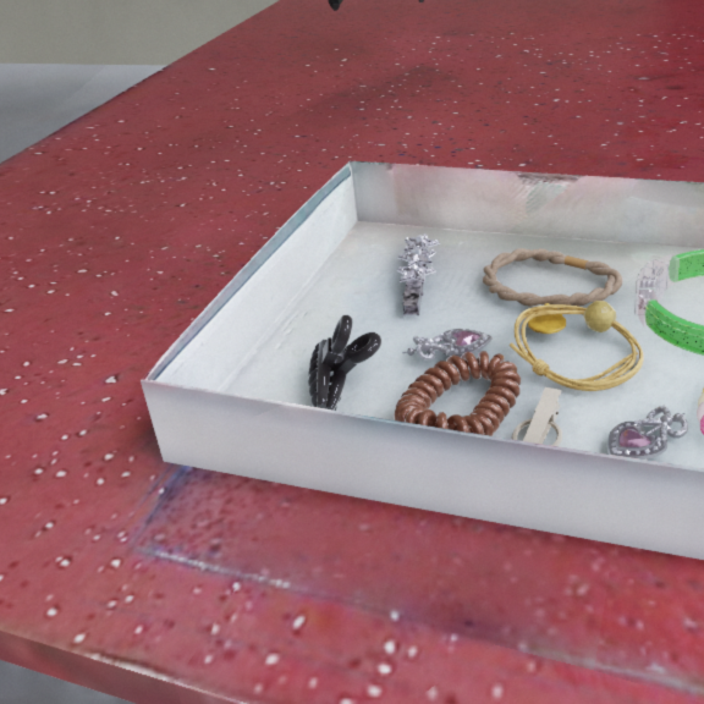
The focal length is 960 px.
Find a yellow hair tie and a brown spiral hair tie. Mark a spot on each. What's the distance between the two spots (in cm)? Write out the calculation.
Yellow hair tie: at (554, 319), depth ≈ 41.4 cm
Brown spiral hair tie: at (505, 394), depth ≈ 36.5 cm
Offset across the image ≈ 4.1 cm
Depth offset = 41.4 − 36.5 = 4.9 cm
Total distance = √(offset across the image² + depth offset²) = √(4.1² + 4.9²) = 6.4 cm
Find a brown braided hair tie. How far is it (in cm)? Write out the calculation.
Location: (521, 298)
Edge pixels: (484, 277), (621, 277)
Size in the image = 621 − 484 = 137 px
Actual size ≈ 6.3 cm
Distance from the camera = focal length × actual size / size in the image = 960 × 6.3 / 137 = 44.1 cm
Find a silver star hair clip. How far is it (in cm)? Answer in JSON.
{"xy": [412, 285], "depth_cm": 44.9}
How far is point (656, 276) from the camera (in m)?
0.42
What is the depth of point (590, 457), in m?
0.30
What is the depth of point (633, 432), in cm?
34.4
